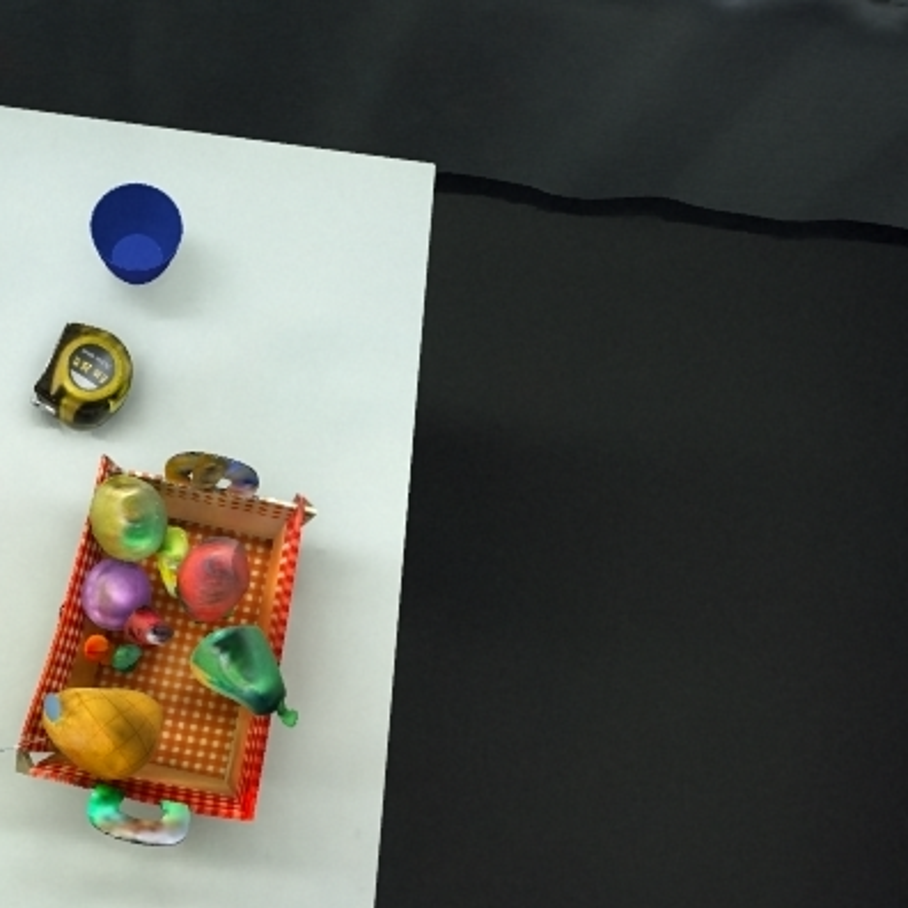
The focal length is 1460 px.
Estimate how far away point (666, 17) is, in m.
1.625
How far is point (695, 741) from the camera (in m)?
2.083
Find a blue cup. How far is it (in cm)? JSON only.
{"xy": [131, 251], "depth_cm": 130.9}
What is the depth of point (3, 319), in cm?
129.0
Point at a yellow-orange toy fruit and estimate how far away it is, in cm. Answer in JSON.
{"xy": [115, 730], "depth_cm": 109.6}
